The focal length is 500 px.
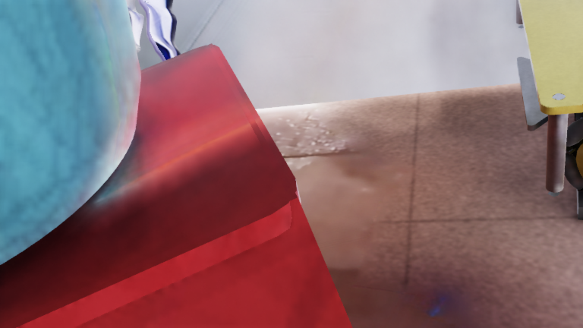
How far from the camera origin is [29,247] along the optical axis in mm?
335

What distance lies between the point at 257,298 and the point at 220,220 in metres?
0.065

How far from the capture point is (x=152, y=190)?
348 millimetres

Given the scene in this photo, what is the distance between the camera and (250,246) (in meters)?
0.305

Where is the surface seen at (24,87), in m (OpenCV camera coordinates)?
(-0.132, -0.038, 0.249)

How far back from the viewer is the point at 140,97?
0.470 m

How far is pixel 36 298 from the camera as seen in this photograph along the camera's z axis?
0.966ft

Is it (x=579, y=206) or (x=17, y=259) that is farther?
(x=579, y=206)

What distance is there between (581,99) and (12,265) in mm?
550

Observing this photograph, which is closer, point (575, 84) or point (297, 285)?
point (297, 285)

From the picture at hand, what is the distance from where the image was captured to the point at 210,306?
1.059 feet

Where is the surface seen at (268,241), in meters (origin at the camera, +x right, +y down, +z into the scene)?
(-0.014, 0.048, 0.310)

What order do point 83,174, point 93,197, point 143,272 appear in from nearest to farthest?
point 143,272 → point 83,174 → point 93,197

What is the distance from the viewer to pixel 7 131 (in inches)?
9.92

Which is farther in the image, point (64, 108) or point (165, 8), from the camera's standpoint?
point (165, 8)

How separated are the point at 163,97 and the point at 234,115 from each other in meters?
0.096

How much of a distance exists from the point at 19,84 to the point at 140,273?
0.119m

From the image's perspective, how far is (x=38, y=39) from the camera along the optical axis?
24.8cm

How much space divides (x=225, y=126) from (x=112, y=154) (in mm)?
86

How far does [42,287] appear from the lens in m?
0.301

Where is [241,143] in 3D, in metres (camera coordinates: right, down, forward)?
(-0.036, -0.015, 0.362)

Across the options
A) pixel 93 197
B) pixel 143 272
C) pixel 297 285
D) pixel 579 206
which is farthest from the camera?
pixel 579 206

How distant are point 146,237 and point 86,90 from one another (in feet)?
0.308
